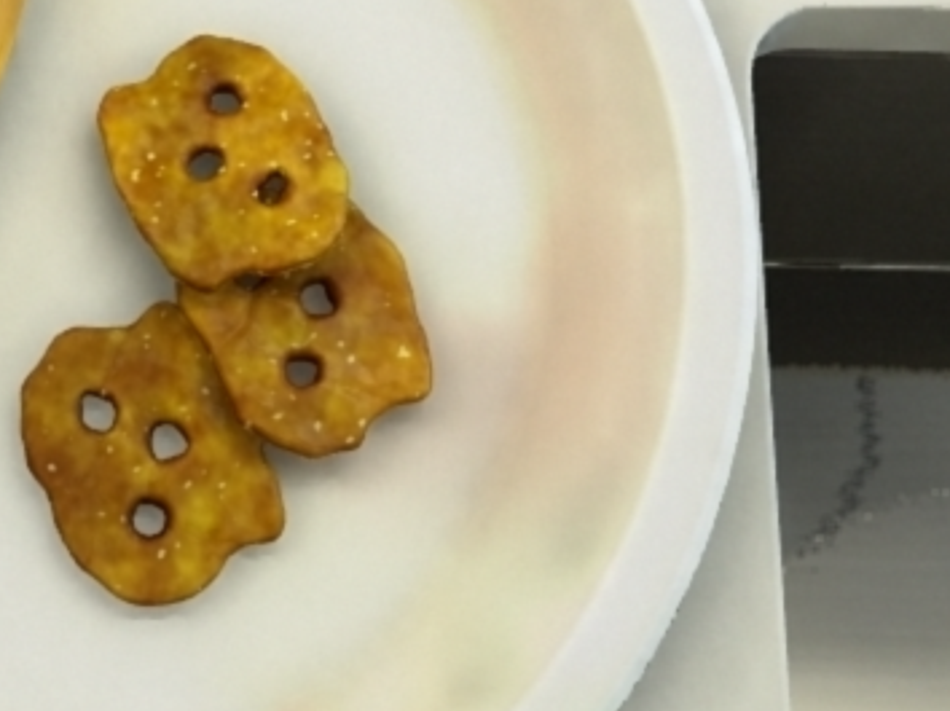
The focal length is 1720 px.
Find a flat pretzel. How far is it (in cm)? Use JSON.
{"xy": [202, 508], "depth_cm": 25.6}
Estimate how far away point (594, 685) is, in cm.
23.8
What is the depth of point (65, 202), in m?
0.275
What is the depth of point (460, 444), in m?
0.263
